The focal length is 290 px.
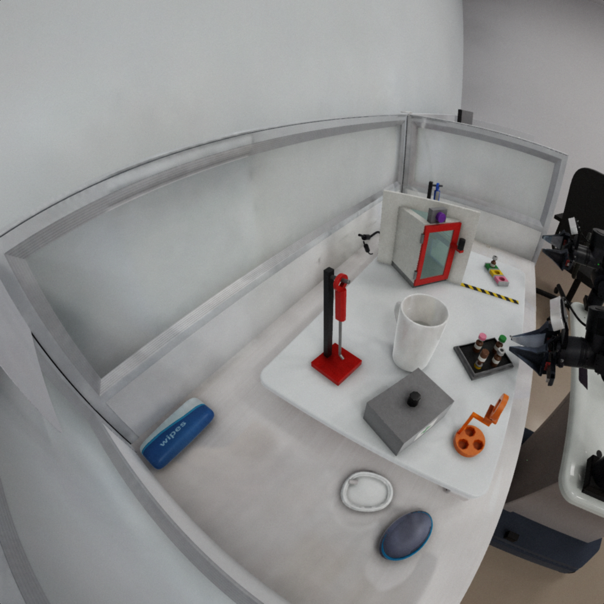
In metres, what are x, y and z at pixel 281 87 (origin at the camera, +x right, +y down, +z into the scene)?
(-0.049, -0.497, 0.553)

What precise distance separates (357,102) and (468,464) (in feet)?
3.377

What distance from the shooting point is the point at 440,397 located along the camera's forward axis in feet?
1.312

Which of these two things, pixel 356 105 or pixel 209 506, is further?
pixel 356 105

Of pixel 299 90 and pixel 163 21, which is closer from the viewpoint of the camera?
pixel 163 21

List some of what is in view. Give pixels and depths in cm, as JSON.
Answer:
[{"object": "gray box", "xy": [410, 418], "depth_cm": 37.9}, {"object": "white box", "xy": [434, 226], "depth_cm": 58.3}, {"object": "mouse", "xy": [402, 532], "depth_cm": 30.7}, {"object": "carrier", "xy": [463, 440], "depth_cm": 37.8}, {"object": "white cup", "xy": [417, 324], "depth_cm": 42.4}, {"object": "post", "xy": [329, 362], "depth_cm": 51.7}]

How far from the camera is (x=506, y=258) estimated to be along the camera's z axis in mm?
902

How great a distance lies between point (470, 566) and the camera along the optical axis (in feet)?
0.856

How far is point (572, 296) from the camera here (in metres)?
1.498

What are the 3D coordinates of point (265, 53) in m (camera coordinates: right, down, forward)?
(-0.078, -0.538, 0.474)

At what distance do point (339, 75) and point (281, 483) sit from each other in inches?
39.94

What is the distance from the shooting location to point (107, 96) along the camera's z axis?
293 millimetres

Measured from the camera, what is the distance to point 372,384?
489mm

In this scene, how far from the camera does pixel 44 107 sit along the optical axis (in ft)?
0.738

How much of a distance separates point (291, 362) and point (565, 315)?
505mm

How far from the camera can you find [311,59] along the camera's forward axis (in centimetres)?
57.9

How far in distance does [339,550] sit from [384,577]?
8.3 cm

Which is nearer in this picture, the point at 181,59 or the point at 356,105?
the point at 181,59
